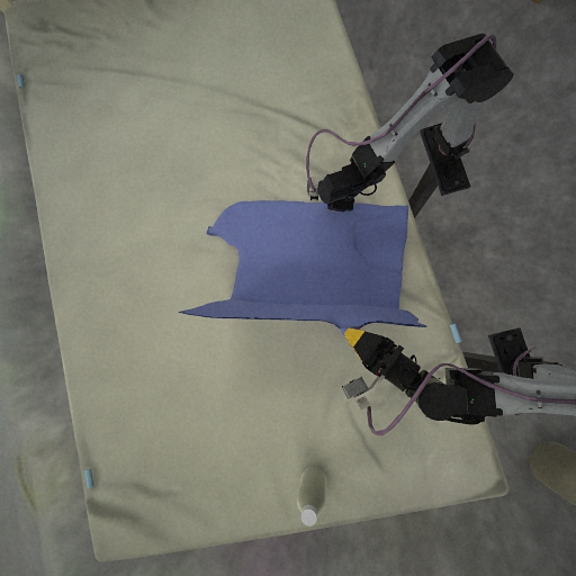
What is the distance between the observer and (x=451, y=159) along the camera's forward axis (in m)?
0.935

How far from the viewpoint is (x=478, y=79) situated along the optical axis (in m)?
0.571

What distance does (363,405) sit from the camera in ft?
2.089

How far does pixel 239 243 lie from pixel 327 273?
28.4 cm

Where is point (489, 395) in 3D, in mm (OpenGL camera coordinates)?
(331, -176, -558)

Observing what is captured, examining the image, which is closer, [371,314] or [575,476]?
[371,314]

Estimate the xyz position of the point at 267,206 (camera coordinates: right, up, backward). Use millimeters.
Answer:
(-63, 248, -1038)

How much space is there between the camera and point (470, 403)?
22.52 inches

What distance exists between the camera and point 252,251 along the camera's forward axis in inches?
40.37

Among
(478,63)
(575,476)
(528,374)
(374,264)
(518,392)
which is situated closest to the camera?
(518,392)

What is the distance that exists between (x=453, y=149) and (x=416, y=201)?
0.415m

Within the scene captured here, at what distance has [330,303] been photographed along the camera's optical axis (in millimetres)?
975

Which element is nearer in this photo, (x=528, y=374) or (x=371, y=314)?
(x=371, y=314)

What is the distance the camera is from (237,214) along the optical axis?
1.049 metres

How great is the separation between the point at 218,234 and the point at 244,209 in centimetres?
11.0

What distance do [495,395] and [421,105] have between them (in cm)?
52.7

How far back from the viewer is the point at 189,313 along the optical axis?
714 millimetres
